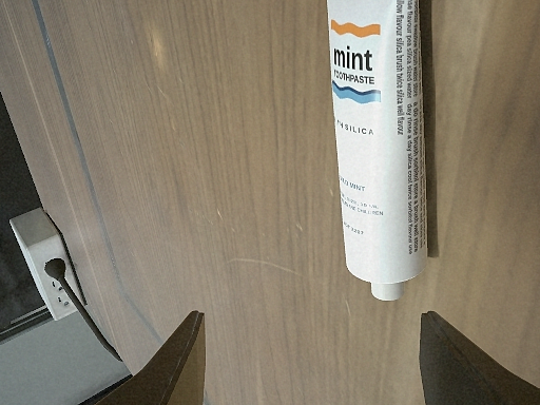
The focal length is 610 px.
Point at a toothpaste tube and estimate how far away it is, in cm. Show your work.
Location: (382, 239)
Opposite edges: (337, 151), (424, 147)
Span in the image = √((424 − 337)² + (151 − 147)²) = 87 px
Physical span ≈ 2.3 cm
Distance from the camera = focal length × physical span ÷ span in the image = 610 × 2.3 ÷ 87 = 16.1 cm
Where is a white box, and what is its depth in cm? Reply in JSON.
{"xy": [52, 256], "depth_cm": 77.5}
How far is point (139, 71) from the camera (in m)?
0.312
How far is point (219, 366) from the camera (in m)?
0.420
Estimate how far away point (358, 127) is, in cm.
15.5
